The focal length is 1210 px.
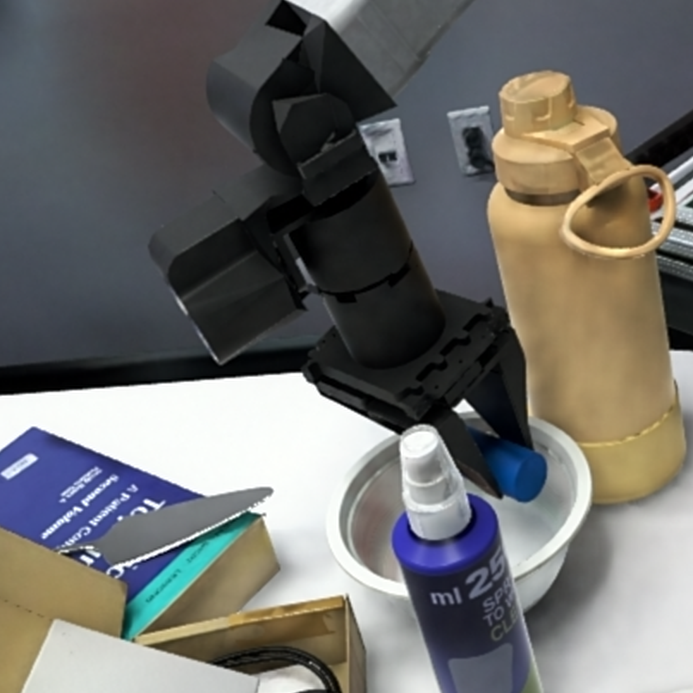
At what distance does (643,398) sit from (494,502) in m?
0.120

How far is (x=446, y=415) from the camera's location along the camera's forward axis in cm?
64.3

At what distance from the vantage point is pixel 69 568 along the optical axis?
2.282 feet

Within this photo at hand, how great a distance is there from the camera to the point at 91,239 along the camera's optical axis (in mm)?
2285

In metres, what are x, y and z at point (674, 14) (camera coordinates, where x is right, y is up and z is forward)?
(0.502, 0.507, 1.810)

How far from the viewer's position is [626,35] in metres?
1.845

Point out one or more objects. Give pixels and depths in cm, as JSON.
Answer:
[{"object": "purple spray bottle", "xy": [492, 678], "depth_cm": 58.5}, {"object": "silver cake server", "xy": [172, 527], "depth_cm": 76.0}]

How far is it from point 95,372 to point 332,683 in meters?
1.884

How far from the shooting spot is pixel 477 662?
57.8cm

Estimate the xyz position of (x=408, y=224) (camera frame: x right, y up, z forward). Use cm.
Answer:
(10.9, 21.5, 212.5)

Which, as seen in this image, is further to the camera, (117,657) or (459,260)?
(459,260)

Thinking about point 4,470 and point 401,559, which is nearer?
point 401,559

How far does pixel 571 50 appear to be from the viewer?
187.8cm

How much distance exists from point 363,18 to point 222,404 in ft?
1.514

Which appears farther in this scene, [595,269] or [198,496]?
[198,496]

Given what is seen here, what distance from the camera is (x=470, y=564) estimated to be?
1.792ft

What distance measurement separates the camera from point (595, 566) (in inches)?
27.93

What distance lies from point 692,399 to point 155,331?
168.7cm
